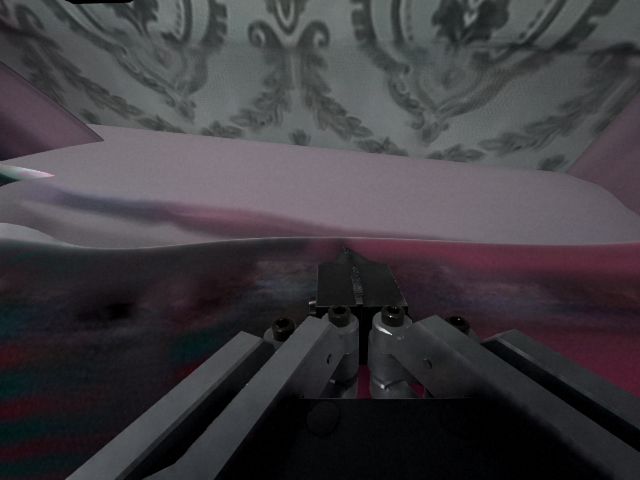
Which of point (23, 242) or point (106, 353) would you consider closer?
point (106, 353)

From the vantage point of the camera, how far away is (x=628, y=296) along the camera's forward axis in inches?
4.89

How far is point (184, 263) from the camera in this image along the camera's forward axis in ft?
0.473

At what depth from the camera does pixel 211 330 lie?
0.373 feet

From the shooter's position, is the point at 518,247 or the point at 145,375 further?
the point at 518,247

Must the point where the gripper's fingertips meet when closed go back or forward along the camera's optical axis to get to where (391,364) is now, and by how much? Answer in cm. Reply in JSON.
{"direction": "back", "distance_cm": 6.9}

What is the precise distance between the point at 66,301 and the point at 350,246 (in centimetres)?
14.6

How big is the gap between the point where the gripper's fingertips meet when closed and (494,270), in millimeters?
78

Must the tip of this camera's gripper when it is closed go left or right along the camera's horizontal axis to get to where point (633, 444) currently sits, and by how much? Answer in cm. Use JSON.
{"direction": "right", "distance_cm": 2.5}

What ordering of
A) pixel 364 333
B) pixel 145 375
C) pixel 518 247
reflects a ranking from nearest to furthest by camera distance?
1. pixel 364 333
2. pixel 145 375
3. pixel 518 247

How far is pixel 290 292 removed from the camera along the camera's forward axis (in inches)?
5.08

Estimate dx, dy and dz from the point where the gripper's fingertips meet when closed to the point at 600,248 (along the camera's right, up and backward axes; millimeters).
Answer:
(155, 1, -28)

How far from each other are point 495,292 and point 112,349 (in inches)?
6.74

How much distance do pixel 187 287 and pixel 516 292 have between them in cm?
15.6

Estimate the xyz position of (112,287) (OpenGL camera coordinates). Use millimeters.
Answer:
(-102, -23, -132)

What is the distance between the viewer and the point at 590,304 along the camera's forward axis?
0.122 m

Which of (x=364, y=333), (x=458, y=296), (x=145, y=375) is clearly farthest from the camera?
(x=458, y=296)

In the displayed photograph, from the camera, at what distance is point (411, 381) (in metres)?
0.065

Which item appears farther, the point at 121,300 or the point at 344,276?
the point at 121,300

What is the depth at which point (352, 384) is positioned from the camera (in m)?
0.066

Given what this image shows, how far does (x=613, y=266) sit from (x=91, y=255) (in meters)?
0.296

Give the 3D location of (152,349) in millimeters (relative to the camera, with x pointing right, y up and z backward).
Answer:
(-69, -45, -111)

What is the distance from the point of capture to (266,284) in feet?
0.432

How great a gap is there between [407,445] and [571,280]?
147 mm

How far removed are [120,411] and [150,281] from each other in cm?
5.4

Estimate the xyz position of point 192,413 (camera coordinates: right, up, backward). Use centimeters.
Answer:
(-1.7, -2.3, -3.6)

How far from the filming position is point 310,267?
140 millimetres
